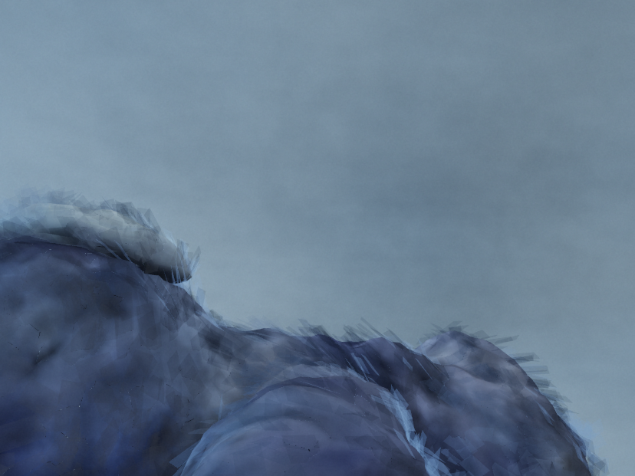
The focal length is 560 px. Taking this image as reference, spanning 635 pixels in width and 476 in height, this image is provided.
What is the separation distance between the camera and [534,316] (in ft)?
0.964

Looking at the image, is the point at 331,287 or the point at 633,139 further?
the point at 331,287

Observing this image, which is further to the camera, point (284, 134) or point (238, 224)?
point (238, 224)

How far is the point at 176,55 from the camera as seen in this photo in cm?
20.6

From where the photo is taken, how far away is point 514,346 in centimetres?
30.9

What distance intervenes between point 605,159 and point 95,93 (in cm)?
20.5

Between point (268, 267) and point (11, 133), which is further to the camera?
point (268, 267)

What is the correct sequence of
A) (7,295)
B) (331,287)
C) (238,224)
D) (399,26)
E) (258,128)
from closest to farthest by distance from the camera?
(7,295) < (399,26) < (258,128) < (238,224) < (331,287)

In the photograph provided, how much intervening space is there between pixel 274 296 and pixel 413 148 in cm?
10.5

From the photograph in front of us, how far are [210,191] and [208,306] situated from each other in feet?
0.238

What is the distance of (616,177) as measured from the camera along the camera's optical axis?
0.240 metres

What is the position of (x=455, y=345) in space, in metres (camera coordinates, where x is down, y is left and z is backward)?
(0.036, -0.046, -0.188)

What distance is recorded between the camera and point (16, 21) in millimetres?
198

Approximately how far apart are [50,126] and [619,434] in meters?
0.377

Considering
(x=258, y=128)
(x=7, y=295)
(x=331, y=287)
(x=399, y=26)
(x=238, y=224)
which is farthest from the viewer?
(x=331, y=287)

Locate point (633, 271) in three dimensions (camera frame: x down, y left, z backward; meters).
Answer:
(0.016, -0.153, -0.274)

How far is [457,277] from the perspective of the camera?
27.6 cm

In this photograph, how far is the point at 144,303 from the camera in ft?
0.397

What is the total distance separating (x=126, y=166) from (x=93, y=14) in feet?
0.202

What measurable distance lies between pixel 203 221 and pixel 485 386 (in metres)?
0.144

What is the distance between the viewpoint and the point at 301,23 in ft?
0.652

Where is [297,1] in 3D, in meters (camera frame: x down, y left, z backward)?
(-0.081, 0.007, -0.194)

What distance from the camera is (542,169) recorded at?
237 mm
